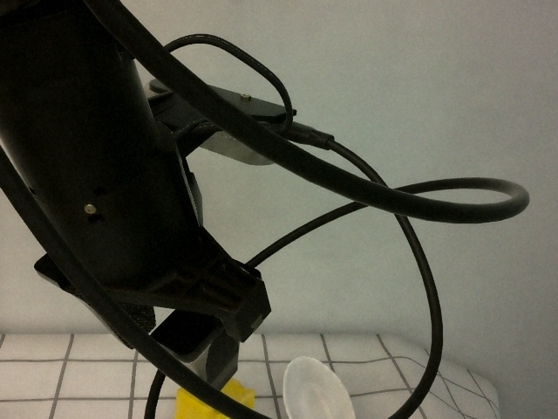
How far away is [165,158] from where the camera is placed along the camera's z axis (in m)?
0.27

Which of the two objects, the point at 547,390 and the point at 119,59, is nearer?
the point at 119,59

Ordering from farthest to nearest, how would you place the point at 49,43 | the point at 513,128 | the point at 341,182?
1. the point at 513,128
2. the point at 49,43
3. the point at 341,182

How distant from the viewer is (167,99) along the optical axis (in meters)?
0.31

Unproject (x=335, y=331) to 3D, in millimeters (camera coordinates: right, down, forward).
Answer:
(45, 98, 519)

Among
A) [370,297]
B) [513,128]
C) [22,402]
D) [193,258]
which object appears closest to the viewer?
[193,258]

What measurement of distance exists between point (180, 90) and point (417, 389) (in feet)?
0.54

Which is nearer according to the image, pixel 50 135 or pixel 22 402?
pixel 50 135

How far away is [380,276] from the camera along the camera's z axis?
507mm

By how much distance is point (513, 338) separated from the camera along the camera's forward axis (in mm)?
554

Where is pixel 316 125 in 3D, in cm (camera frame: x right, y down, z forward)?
(2.6, -5.9, 45.0)

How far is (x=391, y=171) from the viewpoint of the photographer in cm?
47.3

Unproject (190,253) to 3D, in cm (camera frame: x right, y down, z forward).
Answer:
(-3.9, 2.0, 28.7)

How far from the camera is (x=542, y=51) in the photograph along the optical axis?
18.00 inches

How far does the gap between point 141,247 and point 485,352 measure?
386mm

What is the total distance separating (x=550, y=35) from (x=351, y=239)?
20.2 centimetres

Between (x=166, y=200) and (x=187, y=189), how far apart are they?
0.01 metres

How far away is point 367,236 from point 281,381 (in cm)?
12.5

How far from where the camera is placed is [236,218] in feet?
1.53

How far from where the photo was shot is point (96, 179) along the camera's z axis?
0.24m

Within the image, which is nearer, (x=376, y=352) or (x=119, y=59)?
(x=119, y=59)

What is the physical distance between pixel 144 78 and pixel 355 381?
257 millimetres

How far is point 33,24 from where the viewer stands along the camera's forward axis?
0.663 feet
